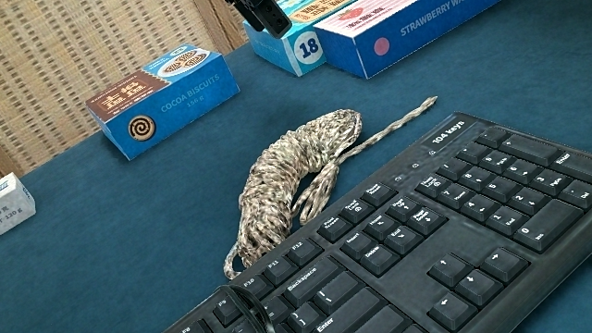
Operator: i need the depth for the spot at column 304, row 132
A. 0.453 m
B. 1.046 m
C. 1.589 m
D. 0.688 m
Robot: A
Operator: i need the depth for the spot at column 61, row 50
A. 0.685 m
B. 0.483 m
C. 0.972 m
Robot: C
Operator: i need the depth for the beige rope hank at column 326, row 139
A. 0.111 m
B. 0.223 m
C. 0.447 m
Robot: C
Operator: i need the depth for the spot at column 368, row 187
A. 0.928 m
B. 0.590 m
C. 1.461 m
D. 0.374 m
Robot: D
Operator: i need the depth for the spot at column 503, row 298
A. 0.269 m
B. 0.567 m
C. 0.390 m
Robot: A
Operator: i need the depth for the spot at column 439, row 262
A. 0.591 m
B. 0.296 m
C. 0.418 m
Robot: B
Operator: which is nearer, the spot at column 365, row 30 or the spot at column 66, row 171
A. the spot at column 66, row 171
B. the spot at column 365, row 30
Robot: B
